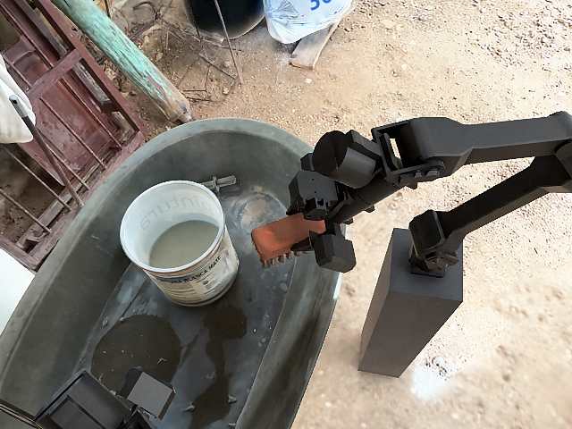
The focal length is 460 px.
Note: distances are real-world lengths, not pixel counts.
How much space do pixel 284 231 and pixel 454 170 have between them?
0.274 m

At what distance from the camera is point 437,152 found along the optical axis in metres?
0.542

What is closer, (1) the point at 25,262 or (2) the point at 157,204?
(2) the point at 157,204

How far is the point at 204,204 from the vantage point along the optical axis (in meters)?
0.859

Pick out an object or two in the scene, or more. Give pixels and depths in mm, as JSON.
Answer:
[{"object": "thin rod", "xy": [52, 161], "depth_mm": 1616}, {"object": "green wooden post", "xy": [134, 63], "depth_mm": 2059}, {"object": "white plastic bucket", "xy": [174, 248], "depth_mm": 900}]

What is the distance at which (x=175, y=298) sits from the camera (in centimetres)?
86.6

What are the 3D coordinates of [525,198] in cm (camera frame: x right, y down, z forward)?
(36.1, -2.4, 69.3)

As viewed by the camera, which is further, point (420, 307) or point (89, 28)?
point (89, 28)

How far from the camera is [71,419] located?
0.385 meters

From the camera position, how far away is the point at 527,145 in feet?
1.863

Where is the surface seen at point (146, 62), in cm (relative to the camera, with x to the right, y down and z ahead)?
(-63.5, -69.2, 209.1)

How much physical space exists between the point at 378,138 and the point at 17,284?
4.592ft

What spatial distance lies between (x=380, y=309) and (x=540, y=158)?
49.0 centimetres

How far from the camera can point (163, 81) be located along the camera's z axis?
7.005ft

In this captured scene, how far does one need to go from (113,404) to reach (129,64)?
1918 millimetres

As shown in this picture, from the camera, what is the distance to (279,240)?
0.720 metres

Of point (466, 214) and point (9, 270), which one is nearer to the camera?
point (466, 214)

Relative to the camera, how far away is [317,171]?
564 mm
